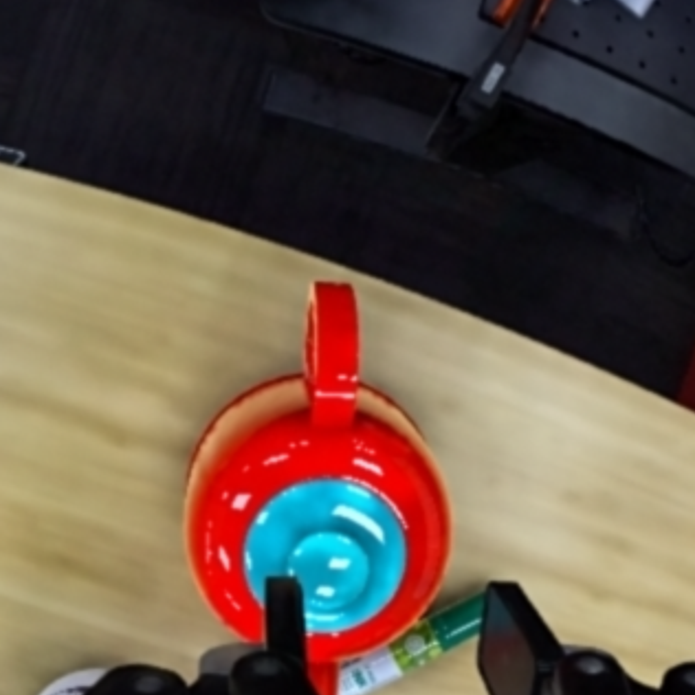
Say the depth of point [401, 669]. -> 33.8 cm
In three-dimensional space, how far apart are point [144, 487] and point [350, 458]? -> 12.2 cm
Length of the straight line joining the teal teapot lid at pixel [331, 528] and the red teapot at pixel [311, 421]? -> 3.7 cm
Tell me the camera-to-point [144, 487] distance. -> 33.8 cm
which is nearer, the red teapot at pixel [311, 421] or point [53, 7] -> the red teapot at pixel [311, 421]
